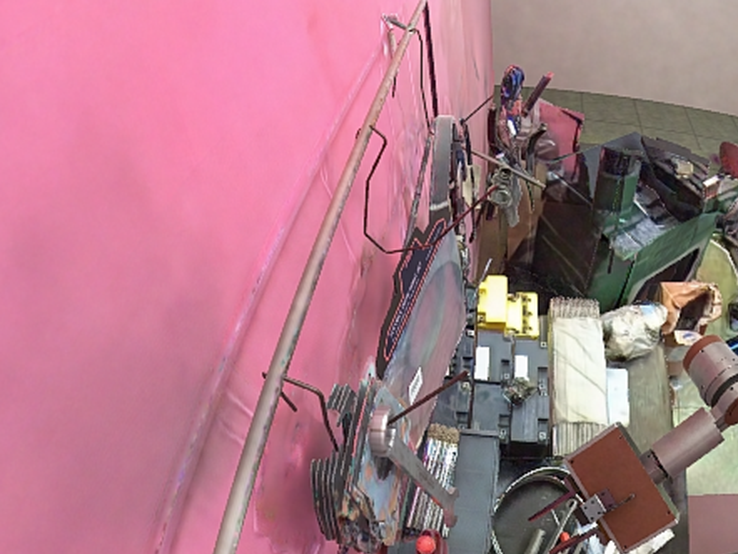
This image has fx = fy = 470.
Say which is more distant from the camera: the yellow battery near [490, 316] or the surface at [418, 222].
yellow battery near [490, 316]

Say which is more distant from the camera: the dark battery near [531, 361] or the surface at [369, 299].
dark battery near [531, 361]

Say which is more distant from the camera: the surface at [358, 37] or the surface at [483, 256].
surface at [483, 256]

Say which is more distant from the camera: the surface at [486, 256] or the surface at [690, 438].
surface at [486, 256]

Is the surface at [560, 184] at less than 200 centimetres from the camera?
Yes

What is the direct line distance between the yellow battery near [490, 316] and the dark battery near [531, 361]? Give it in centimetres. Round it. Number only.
12

